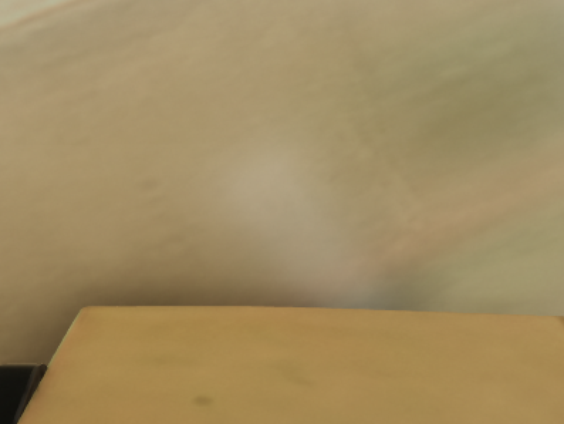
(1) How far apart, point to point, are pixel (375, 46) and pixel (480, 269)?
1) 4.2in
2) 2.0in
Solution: 2
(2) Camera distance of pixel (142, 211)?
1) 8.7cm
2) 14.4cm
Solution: 2
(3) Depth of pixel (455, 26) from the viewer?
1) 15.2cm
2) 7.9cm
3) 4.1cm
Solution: 1
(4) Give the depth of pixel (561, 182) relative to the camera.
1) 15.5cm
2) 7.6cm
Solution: 1
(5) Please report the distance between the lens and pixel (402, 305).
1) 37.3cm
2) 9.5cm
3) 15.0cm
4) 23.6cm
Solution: 3
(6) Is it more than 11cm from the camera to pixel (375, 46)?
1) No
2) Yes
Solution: 2
